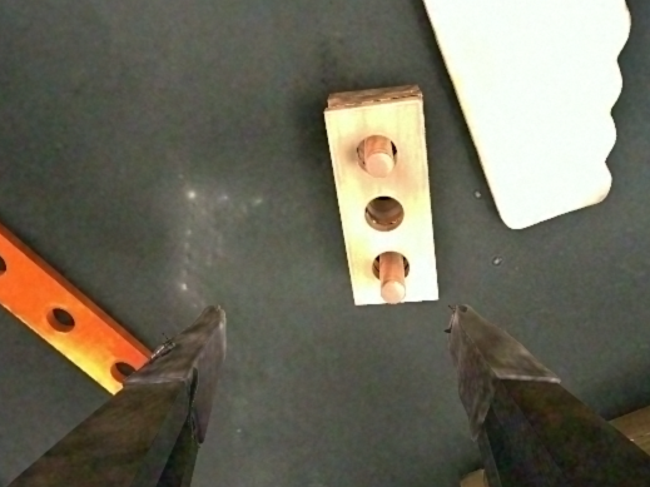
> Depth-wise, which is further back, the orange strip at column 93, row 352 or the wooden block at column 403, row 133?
the orange strip
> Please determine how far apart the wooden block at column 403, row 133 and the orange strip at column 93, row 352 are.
16.8 cm
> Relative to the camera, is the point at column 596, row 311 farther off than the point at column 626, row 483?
yes
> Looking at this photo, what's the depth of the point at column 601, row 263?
19.8 cm
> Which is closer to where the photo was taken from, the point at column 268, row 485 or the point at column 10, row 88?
the point at column 10, row 88
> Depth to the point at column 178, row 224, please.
20.8 cm
